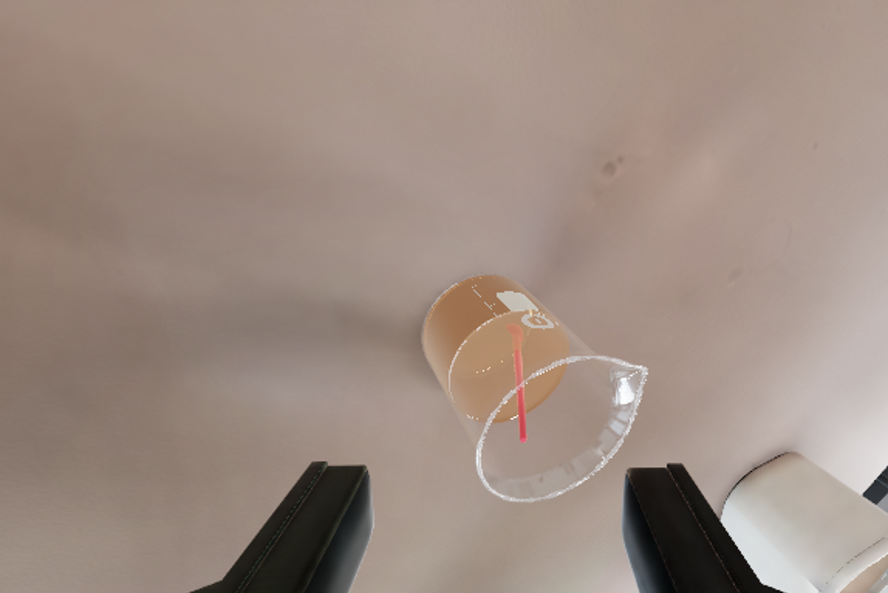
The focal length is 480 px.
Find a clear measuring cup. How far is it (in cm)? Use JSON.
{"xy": [498, 352], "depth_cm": 20.2}
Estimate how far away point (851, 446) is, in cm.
62.9
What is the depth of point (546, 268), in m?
0.281
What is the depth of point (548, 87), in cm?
23.0
